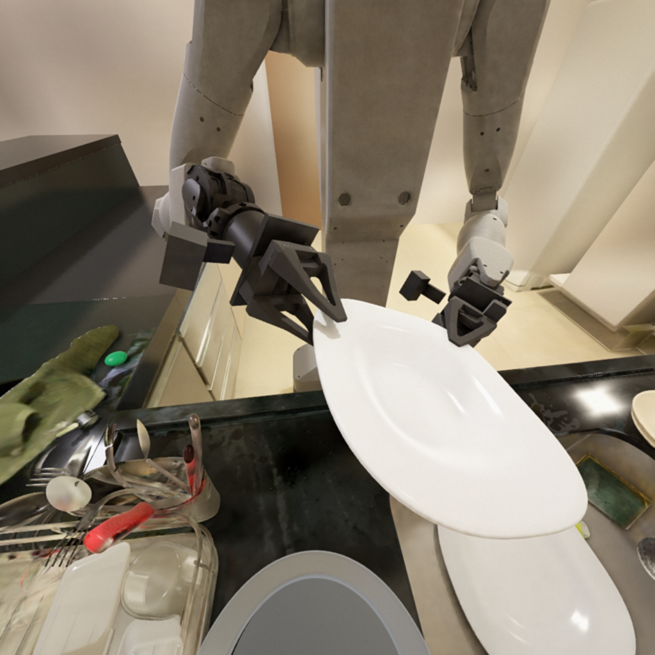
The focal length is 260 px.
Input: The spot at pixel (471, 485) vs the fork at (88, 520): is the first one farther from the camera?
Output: nope
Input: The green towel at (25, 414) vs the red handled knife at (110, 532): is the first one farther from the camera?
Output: yep
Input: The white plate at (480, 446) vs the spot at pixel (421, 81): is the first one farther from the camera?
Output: nope
